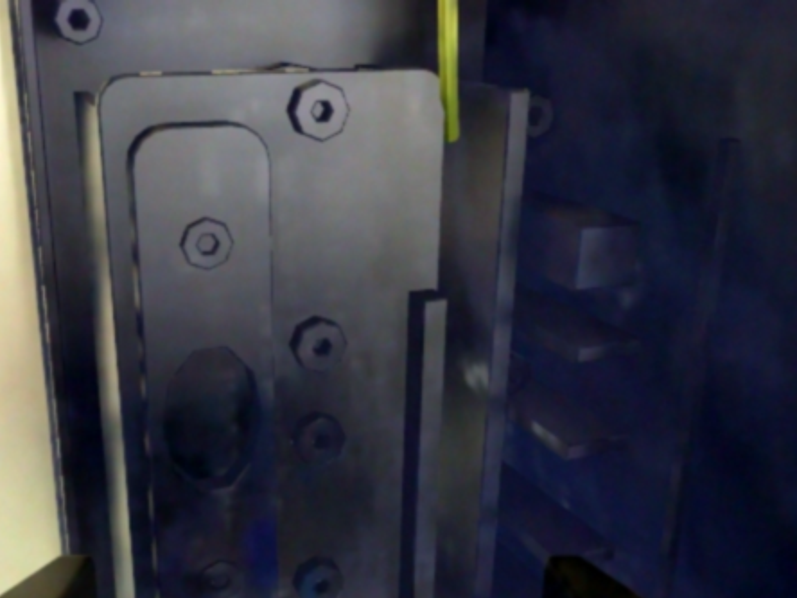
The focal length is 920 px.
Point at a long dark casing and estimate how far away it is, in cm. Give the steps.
Position in the image: (313, 494)
Endpoints: (97, 358), (444, 355)
Apparent size = √((444 - 97)² + (358 - 355)²) = 347 px
Real size ≈ 5.1 cm
Depth = focal length · real size / apparent size = 920 · 5.1 / 347 = 13.5 cm
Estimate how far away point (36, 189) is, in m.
0.136
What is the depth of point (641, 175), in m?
0.127
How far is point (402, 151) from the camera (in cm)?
12.9
